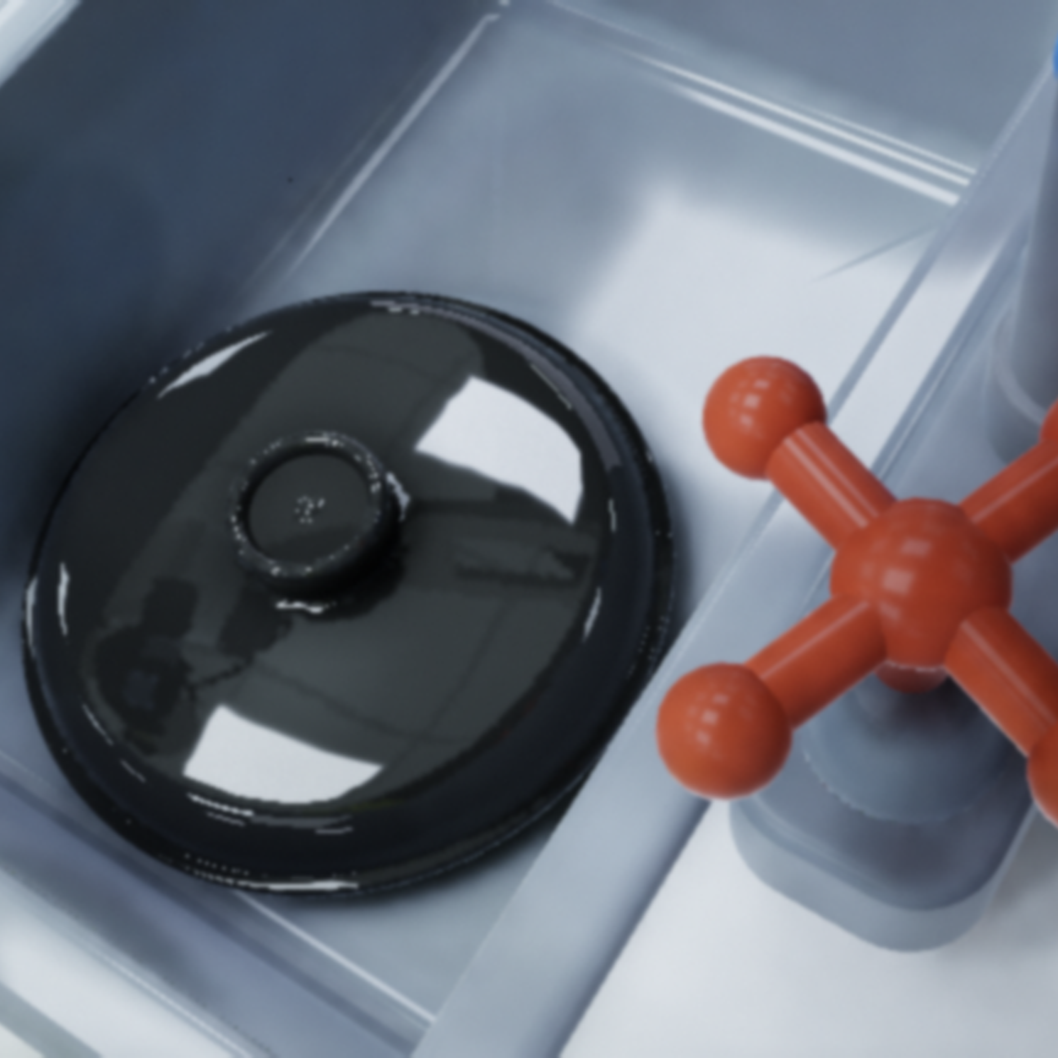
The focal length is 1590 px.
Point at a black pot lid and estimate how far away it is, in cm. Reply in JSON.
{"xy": [336, 540], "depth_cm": 27.4}
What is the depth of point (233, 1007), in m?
0.208
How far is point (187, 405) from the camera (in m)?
0.303
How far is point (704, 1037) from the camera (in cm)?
19.2
